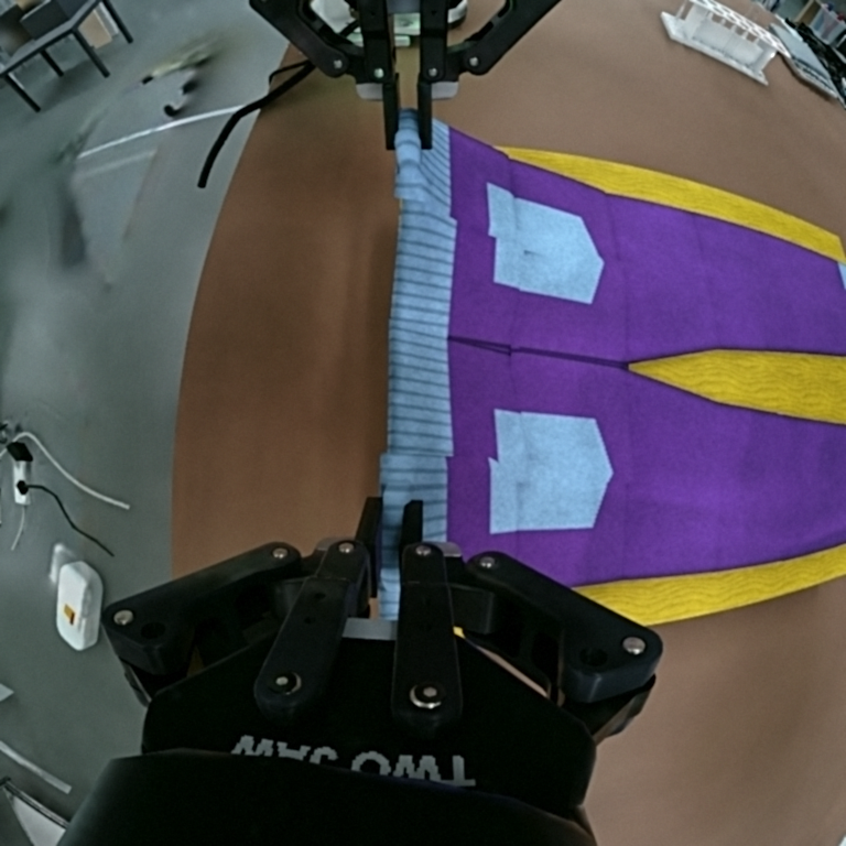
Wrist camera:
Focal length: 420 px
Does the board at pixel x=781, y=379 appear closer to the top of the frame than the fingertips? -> yes
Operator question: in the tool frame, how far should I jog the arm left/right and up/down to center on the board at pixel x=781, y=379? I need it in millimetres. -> right 304 mm / up 51 mm
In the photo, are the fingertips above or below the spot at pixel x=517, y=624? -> above
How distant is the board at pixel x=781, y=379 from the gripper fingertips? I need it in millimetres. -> 331 mm
